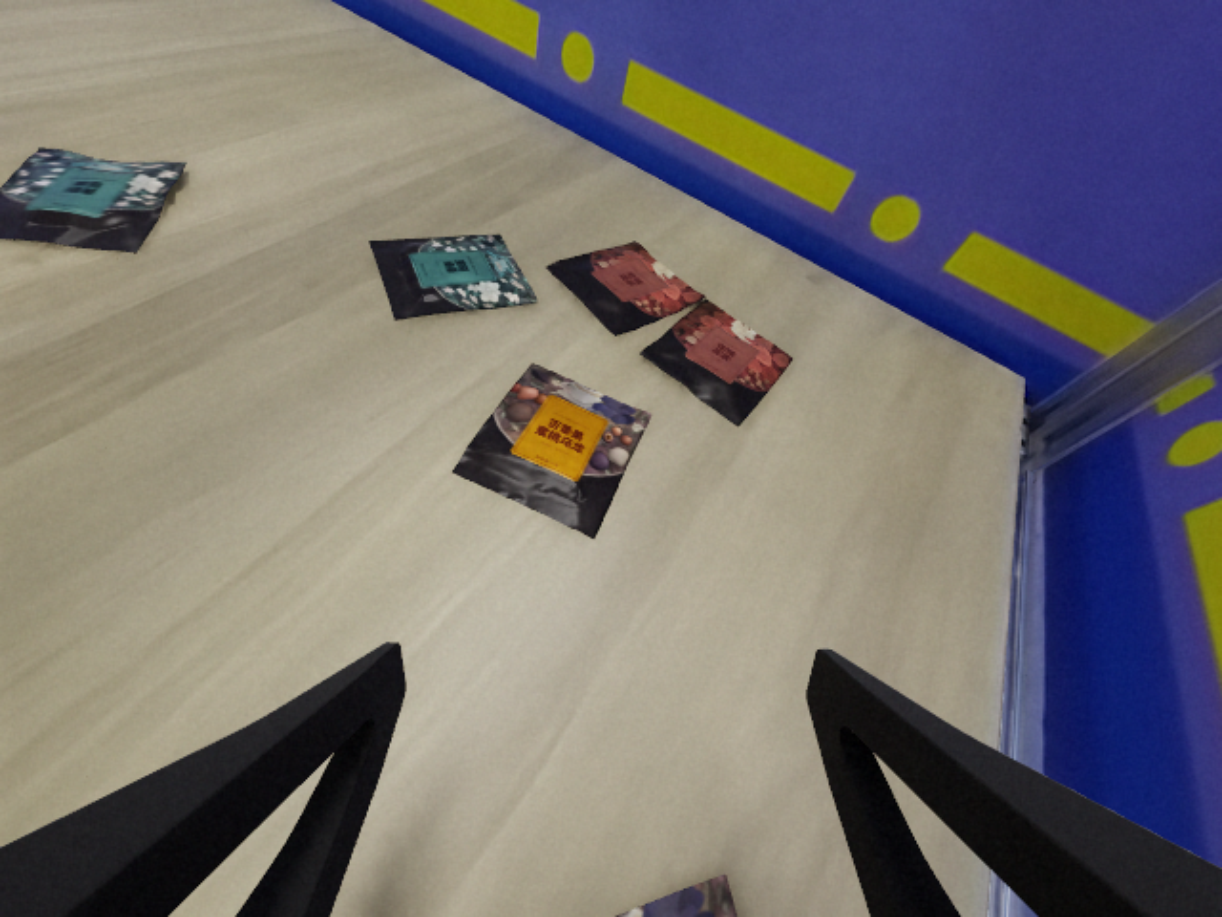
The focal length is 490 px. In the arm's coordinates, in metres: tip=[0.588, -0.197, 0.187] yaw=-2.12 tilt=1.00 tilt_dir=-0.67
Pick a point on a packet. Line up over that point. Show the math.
Packet: at (115, 191)
Going straight down, the gripper lands at: (548, 729)
Offset right in the picture ~ -0.291 m
Offset up in the picture ~ 0.274 m
Picture right, in the arm's axes = (cos(yaw), sin(yaw)) = (cos(-2.12), sin(-2.12)) = (-0.522, -0.853)
Picture up, in the arm's axes = (-sin(yaw), cos(yaw)) = (0.853, -0.522)
Move = offset right * picture right + offset up * picture up = -0.291 * (-0.522, -0.853) + 0.274 * (0.853, -0.522) = (0.386, 0.105) m
Goal = tip + move = (0.588, -0.197) + (0.386, 0.105) = (0.974, -0.092) m
Length of the move = sqrt(0.386**2 + 0.105**2) = 0.400 m
Lined up already (within 0.02 m)? 0.400 >= 0.02, so no
